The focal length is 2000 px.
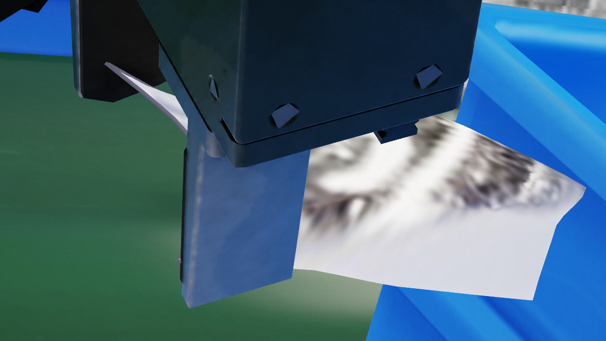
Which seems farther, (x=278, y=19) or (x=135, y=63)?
(x=135, y=63)

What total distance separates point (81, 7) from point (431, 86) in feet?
0.409

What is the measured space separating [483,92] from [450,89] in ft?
0.929

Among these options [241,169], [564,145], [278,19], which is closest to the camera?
[278,19]

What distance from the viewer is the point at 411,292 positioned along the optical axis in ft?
2.075

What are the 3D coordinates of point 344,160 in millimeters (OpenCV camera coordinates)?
(9, -2, 454)

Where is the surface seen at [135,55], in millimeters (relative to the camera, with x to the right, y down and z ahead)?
(-38, -26, 458)

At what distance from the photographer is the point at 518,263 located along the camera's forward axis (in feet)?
1.570

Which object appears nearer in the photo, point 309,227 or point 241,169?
point 241,169

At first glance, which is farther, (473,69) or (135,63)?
(473,69)

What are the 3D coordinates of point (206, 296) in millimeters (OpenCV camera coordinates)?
(-20, 27, 422)

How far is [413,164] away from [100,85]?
0.074 m

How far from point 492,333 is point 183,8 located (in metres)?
0.292

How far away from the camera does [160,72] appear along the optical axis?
466 mm

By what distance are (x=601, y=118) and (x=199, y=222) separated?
308mm

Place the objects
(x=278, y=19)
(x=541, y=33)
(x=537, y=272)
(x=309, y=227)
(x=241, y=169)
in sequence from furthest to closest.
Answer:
1. (x=541, y=33)
2. (x=537, y=272)
3. (x=309, y=227)
4. (x=241, y=169)
5. (x=278, y=19)

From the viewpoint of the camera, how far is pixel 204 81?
1.104 ft

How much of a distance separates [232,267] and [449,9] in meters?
0.108

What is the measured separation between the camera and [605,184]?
0.567 metres

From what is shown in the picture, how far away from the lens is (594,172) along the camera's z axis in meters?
0.571

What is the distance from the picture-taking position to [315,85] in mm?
328

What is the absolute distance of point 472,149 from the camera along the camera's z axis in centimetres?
47.7

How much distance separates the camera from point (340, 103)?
334 millimetres
